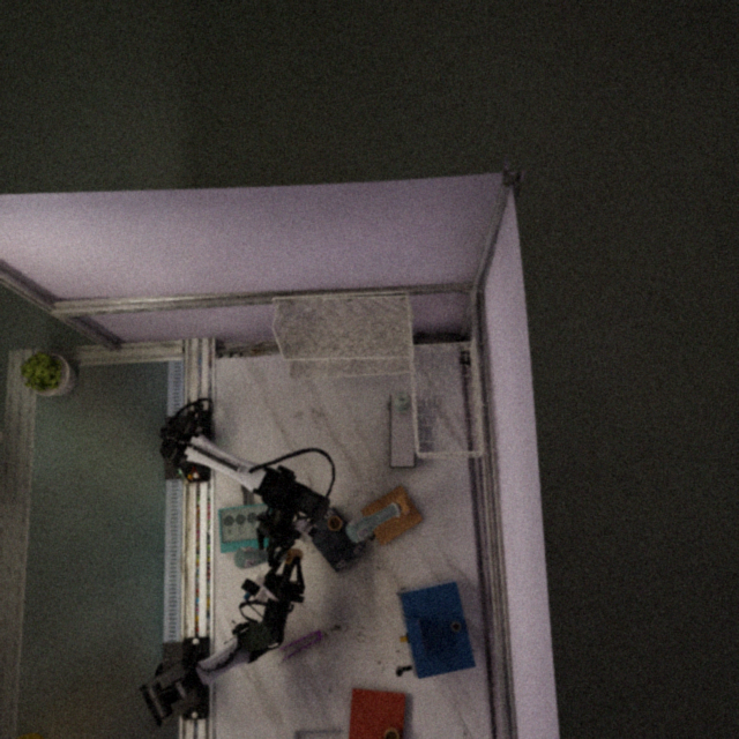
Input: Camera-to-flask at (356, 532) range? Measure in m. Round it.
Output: 1.7 m
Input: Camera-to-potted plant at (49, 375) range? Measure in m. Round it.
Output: 2.0 m
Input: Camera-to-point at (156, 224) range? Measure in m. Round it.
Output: 1.4 m
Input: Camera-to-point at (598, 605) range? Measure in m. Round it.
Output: 2.6 m
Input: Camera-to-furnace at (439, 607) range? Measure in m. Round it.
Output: 1.8 m
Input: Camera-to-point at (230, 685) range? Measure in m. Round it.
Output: 1.9 m
